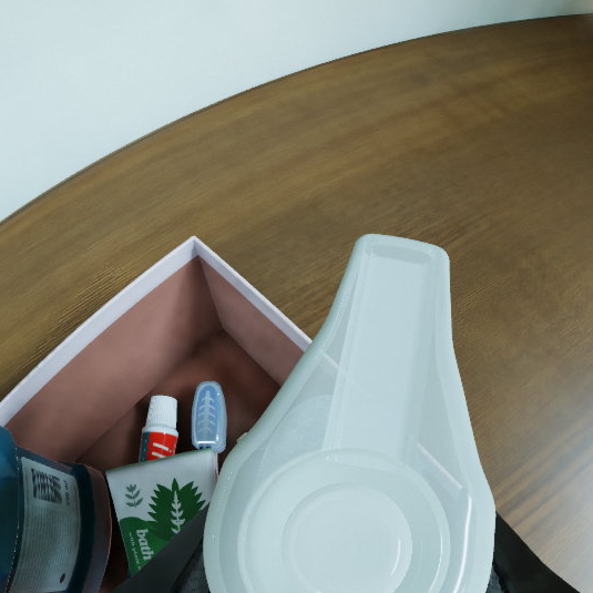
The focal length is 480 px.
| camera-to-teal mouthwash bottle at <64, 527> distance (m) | 0.185 |
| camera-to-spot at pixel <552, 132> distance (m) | 0.404 |
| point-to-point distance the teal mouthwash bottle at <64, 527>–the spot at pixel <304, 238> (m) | 0.234 |
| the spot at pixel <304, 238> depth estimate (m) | 0.333 |
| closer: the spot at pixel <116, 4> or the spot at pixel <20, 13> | spot at pixel <20, 13> |
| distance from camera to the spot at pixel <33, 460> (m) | 0.177 |
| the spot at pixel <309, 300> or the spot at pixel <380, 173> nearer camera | spot at pixel <309, 300> |
